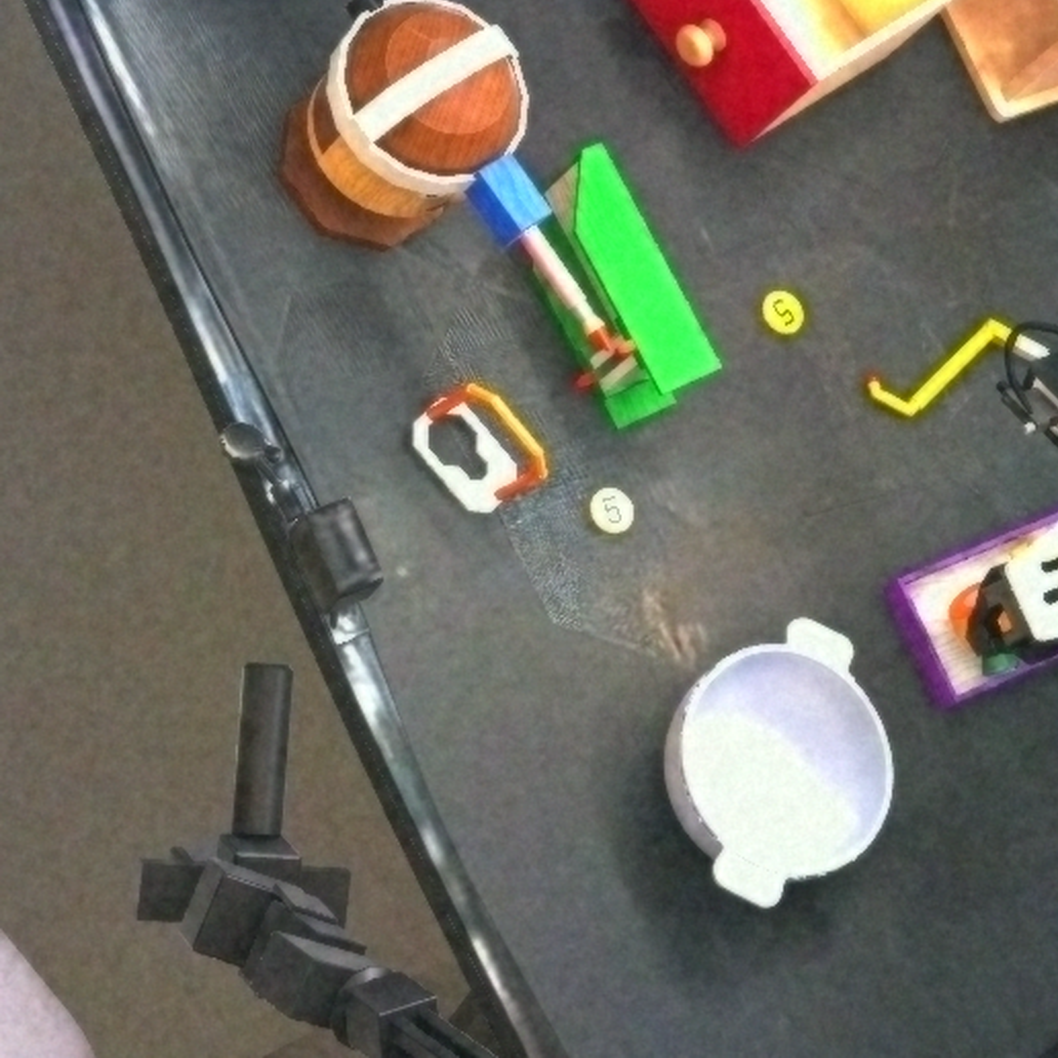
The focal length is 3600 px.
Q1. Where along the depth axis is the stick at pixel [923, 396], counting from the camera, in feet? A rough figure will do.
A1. 6 feet

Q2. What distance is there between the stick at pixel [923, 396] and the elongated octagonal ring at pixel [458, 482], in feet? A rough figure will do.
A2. 1 foot

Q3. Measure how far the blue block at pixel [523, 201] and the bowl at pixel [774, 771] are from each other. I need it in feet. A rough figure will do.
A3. 1 foot

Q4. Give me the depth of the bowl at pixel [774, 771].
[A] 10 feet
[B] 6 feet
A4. B

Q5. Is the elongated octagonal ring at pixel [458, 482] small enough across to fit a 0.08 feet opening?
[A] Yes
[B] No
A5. B

